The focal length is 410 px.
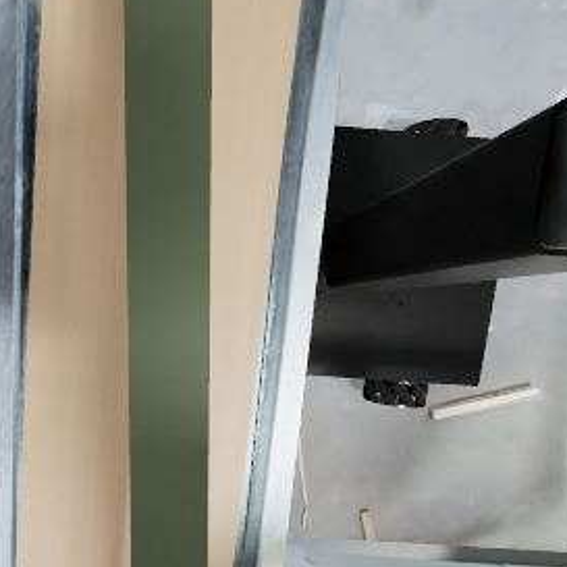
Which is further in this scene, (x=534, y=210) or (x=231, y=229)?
(x=534, y=210)

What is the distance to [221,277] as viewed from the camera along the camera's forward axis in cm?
29.5

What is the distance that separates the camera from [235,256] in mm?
299

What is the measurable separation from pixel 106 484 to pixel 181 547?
9.60 inches

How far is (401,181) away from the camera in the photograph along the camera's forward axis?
1063 millimetres

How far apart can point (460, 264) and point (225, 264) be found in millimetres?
376

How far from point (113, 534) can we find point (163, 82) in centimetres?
30.7

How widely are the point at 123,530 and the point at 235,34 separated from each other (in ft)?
1.173

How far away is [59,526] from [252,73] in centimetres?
35.0

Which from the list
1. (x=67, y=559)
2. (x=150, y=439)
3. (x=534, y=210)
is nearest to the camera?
(x=150, y=439)

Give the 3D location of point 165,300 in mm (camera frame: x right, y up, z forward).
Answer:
(-22, -4, 72)

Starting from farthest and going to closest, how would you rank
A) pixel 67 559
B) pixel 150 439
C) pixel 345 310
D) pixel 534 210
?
pixel 345 310, pixel 534 210, pixel 67 559, pixel 150 439

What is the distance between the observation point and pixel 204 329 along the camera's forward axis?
73 mm

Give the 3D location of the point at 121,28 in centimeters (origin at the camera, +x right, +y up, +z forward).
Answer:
(-11.4, 16.1, 29.0)

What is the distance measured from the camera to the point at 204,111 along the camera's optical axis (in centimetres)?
7.8

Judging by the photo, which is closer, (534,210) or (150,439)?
(150,439)

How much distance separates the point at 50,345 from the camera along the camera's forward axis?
0.842ft

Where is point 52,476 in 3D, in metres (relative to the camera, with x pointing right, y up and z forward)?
(-0.171, -0.143, 0.247)

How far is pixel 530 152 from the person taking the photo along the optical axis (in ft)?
1.667

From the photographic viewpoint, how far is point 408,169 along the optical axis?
106.8cm

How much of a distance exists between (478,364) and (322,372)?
367 millimetres

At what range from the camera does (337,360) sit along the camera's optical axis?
3.264ft

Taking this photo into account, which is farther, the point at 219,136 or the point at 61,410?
the point at 219,136
